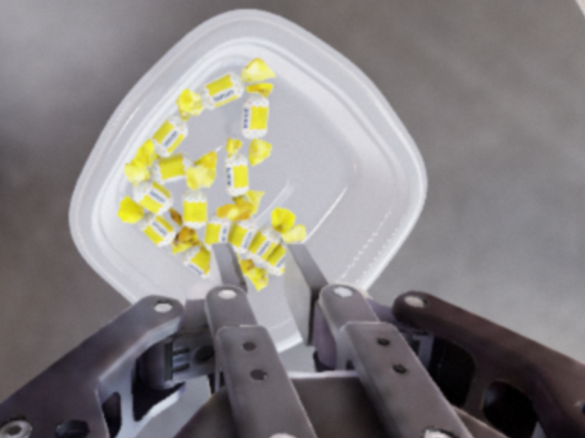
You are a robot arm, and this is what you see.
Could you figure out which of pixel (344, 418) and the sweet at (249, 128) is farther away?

The sweet at (249, 128) sits farther back.

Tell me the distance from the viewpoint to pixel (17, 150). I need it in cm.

25.3 centimetres, roughly.

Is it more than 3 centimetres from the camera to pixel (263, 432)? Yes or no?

yes

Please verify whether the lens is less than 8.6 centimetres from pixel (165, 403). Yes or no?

no

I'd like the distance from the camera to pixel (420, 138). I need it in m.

0.313 metres from the camera.

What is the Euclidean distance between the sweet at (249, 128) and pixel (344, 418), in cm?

20.6 centimetres

